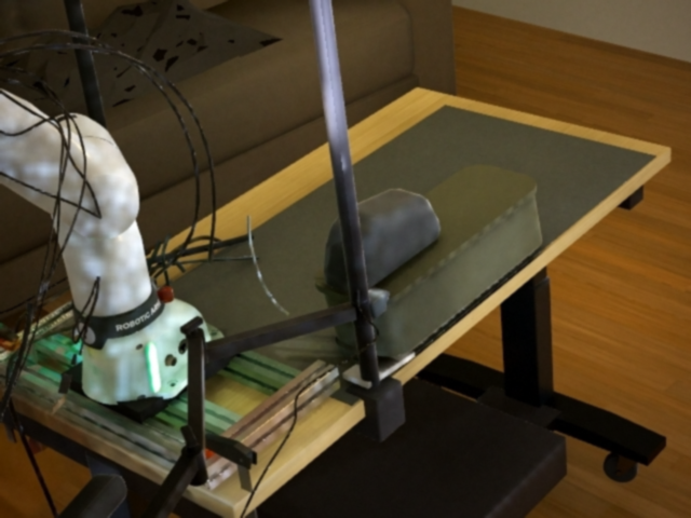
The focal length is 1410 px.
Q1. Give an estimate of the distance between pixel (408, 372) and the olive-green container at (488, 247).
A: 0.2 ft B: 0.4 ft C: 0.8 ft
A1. C

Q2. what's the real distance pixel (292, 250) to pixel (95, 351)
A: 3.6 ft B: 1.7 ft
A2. B

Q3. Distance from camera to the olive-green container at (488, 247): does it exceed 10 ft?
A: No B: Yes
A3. A

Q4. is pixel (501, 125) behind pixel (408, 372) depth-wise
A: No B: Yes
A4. B

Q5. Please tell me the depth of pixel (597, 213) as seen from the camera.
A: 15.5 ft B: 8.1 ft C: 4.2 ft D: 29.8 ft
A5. B

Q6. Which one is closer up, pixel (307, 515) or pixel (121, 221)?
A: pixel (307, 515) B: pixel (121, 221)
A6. B

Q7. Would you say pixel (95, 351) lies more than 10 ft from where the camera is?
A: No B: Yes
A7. A

